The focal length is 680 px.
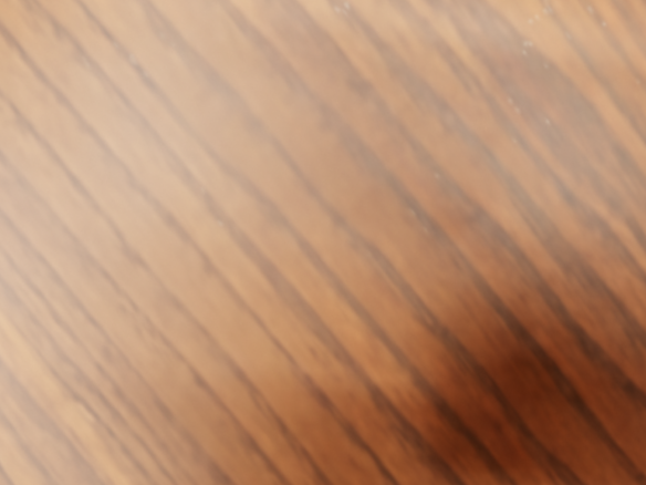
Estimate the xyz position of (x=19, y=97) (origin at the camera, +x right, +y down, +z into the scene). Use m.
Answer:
(-0.060, -0.029, 0.135)

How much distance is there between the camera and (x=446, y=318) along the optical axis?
13.4 cm

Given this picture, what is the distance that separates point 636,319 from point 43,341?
120 millimetres

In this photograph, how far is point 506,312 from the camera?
0.13m

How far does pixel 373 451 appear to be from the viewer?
0.455 ft

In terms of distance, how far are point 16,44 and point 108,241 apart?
4.2cm

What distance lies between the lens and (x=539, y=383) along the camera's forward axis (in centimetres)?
13.4

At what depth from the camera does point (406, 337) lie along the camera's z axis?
13.5cm

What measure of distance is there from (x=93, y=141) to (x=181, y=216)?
0.02 meters

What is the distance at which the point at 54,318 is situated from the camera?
141 millimetres

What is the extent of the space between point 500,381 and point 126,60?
9.7 centimetres

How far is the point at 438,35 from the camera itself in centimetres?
12.7

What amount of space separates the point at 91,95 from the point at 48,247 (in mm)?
32

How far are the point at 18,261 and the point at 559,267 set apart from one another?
4.28 inches

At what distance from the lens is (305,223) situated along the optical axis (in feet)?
0.44

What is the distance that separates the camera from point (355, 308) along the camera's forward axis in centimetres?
13.5

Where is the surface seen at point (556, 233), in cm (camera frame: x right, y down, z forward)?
(4.5, -0.2, 13.0)

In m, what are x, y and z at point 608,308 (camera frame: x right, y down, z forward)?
(0.056, 0.013, 0.131)
